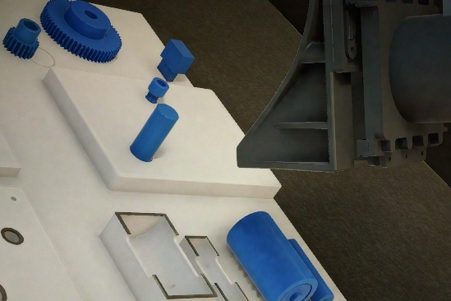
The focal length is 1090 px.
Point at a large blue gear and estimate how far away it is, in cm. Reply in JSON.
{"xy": [75, 25], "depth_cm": 78.2}
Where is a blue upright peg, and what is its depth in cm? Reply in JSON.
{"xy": [156, 120], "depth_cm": 67.8}
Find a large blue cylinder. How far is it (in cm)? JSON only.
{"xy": [269, 266], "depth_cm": 66.1}
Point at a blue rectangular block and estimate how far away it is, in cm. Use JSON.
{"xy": [175, 55], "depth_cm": 81.7}
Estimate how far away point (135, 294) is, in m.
0.60
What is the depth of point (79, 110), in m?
0.69
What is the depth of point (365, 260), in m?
0.80
